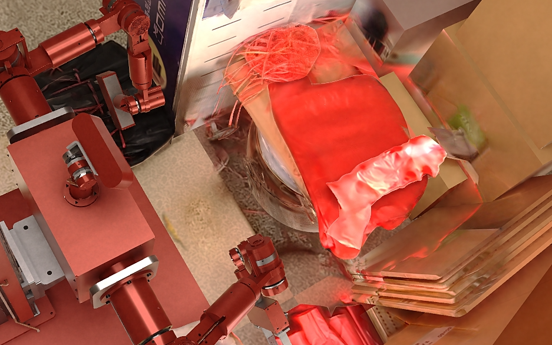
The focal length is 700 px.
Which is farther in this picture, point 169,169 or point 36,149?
point 169,169

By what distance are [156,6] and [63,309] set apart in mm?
832

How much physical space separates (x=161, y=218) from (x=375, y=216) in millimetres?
732

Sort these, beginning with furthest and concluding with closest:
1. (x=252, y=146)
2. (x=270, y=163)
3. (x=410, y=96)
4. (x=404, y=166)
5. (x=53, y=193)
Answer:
1. (x=410, y=96)
2. (x=252, y=146)
3. (x=270, y=163)
4. (x=404, y=166)
5. (x=53, y=193)

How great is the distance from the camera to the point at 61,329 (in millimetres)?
1794

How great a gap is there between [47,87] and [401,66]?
113.4 centimetres

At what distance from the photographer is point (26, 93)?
1.494 meters

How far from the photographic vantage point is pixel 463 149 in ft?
6.936

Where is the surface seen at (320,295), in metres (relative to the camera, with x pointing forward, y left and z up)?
(2.247, -0.141, -0.394)

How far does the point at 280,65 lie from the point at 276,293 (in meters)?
0.693

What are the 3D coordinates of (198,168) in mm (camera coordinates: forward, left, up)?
(2329, 255, 15)

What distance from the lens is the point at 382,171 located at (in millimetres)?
1821

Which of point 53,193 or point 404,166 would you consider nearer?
point 53,193

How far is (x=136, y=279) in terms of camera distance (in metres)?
1.394

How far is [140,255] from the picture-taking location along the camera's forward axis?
4.734 ft

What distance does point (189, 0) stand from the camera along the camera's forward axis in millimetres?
1668

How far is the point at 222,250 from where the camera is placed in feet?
7.335

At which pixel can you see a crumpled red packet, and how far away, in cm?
[364,185], 178.2 cm
